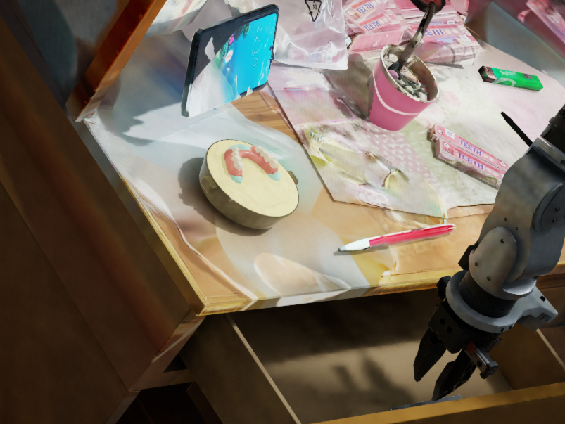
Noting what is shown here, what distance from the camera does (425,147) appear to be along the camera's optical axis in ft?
8.235

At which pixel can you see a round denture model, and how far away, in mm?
(231,175), 2262 mm

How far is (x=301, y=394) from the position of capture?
2.310 metres

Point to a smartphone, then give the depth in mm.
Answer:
[234, 69], 2324 mm

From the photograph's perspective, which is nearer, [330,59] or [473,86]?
[330,59]

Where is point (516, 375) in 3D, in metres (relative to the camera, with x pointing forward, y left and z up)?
(2.482, -0.216, -0.150)

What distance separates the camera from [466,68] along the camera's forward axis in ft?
8.709

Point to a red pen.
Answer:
(421,232)

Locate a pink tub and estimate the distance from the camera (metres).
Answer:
[382, 103], 2.476 metres

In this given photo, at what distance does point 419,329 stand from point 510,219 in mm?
270

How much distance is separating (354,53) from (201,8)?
0.190 m

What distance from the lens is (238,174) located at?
7.416ft

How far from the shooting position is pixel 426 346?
2.339m

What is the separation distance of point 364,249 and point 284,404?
0.665ft

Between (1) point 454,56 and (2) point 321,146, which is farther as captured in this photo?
(1) point 454,56

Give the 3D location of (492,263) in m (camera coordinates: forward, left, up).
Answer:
(2.247, -0.176, -0.043)

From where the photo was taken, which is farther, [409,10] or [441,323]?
[409,10]

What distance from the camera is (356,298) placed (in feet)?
8.051

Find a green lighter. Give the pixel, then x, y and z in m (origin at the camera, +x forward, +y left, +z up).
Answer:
(532,84), at (2.684, -0.249, 0.127)

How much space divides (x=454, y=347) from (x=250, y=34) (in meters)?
0.323

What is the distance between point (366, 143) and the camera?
2.460 metres

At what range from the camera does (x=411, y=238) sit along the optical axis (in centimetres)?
238.0
